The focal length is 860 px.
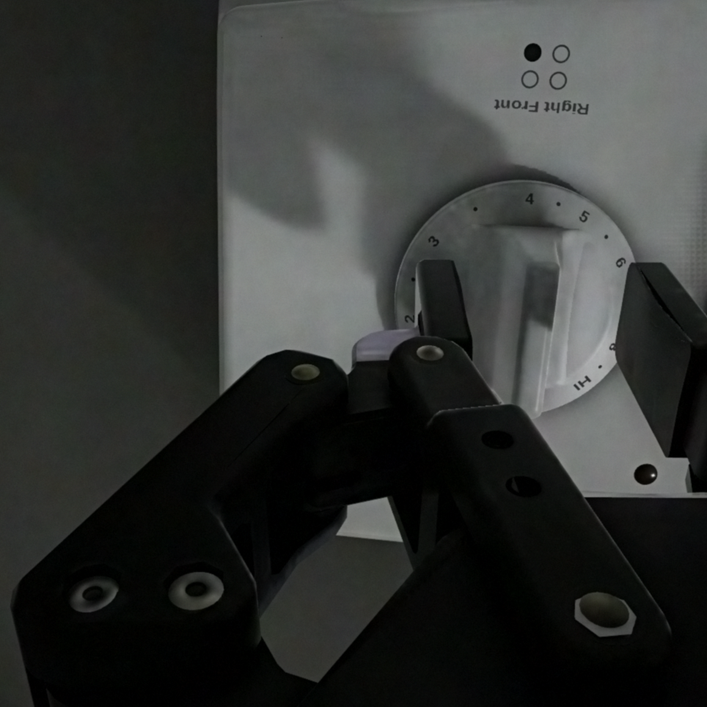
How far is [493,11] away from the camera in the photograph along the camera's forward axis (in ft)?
0.589

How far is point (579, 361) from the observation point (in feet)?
0.643

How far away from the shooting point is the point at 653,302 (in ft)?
0.494

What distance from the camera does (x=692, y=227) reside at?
0.192m

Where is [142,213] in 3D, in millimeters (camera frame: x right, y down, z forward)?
(-78, -52, 318)

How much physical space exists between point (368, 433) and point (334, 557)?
0.684 ft

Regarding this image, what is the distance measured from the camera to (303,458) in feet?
0.397

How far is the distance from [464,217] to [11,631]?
9.60 inches

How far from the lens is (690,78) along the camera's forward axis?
18.2 cm

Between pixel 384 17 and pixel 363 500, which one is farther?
pixel 384 17

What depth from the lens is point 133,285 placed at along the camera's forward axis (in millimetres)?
319

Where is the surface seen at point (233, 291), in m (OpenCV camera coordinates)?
(-0.028, -0.015, 0.202)

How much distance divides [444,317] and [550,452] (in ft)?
0.159

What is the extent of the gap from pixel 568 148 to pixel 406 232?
0.130 feet

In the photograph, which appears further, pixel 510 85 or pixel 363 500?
pixel 510 85

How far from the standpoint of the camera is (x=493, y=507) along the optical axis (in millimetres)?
89

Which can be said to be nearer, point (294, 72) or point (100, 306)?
point (294, 72)

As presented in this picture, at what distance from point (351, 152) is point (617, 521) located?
0.383 ft

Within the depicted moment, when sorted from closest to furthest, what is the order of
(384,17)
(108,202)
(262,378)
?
1. (262,378)
2. (384,17)
3. (108,202)

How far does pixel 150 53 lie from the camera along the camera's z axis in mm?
316

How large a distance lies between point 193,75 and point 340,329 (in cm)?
15.8

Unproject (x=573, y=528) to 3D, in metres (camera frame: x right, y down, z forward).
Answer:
(0.022, 0.017, 0.086)

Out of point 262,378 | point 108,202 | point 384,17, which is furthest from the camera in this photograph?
point 108,202
